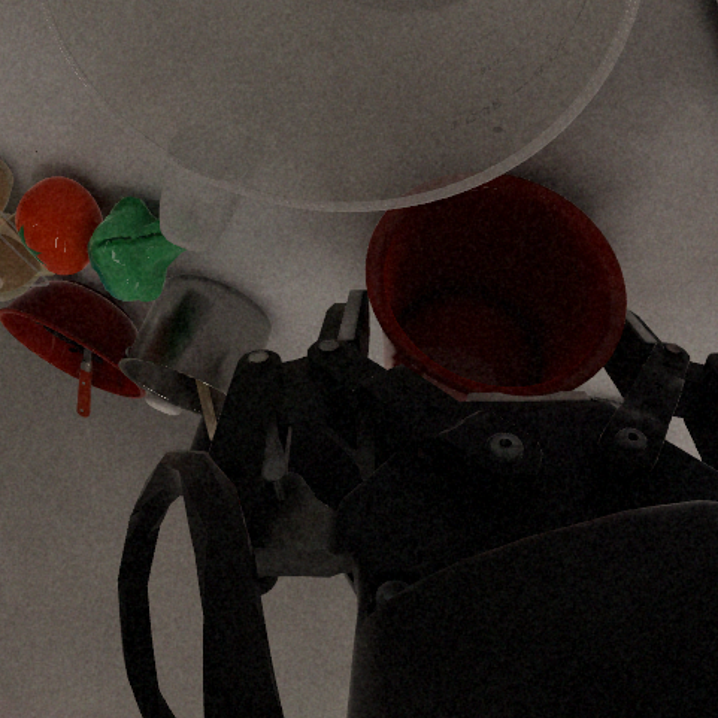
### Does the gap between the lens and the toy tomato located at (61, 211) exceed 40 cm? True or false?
false

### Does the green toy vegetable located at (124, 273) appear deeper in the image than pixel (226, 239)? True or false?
false

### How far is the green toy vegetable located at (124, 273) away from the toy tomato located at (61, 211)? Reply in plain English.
As the crow flies, the green toy vegetable located at (124, 273) to the toy tomato located at (61, 211) is 5.2 cm.

